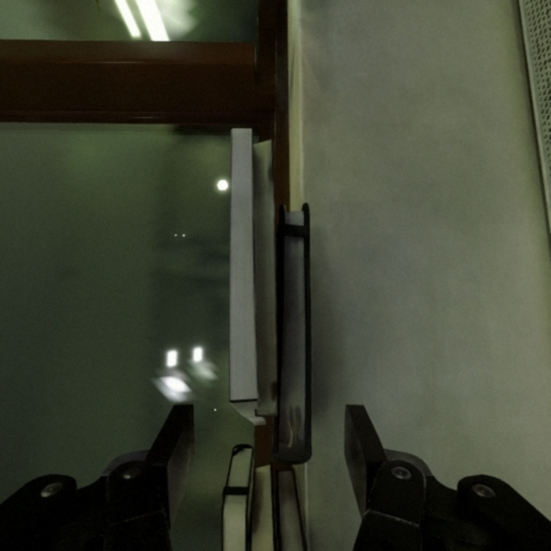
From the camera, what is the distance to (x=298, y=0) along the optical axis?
0.32 meters

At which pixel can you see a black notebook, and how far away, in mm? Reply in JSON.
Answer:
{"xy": [234, 541], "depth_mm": 234}

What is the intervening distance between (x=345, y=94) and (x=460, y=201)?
0.405 ft

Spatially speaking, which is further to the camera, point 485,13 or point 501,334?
point 485,13

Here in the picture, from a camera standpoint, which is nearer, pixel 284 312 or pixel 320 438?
pixel 284 312

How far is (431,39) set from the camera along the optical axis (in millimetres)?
309

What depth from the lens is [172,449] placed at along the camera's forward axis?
11.3 cm

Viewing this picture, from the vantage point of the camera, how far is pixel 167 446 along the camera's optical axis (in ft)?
0.38

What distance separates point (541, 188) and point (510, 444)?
190 mm

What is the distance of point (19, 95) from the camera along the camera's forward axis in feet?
1.56

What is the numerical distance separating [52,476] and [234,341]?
0.07 meters

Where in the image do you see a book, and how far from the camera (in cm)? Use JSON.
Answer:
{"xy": [239, 170], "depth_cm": 17.3}

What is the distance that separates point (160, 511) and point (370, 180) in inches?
10.27

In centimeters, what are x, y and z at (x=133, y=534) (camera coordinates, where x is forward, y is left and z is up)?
(7.4, 2.8, -5.1)

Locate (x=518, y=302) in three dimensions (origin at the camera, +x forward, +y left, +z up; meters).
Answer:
(0.271, -0.176, -0.020)

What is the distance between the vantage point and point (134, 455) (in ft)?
0.38

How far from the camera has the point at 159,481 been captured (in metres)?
0.11

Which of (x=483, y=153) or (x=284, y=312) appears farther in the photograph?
(x=483, y=153)

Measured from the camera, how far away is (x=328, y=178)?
0.29 m
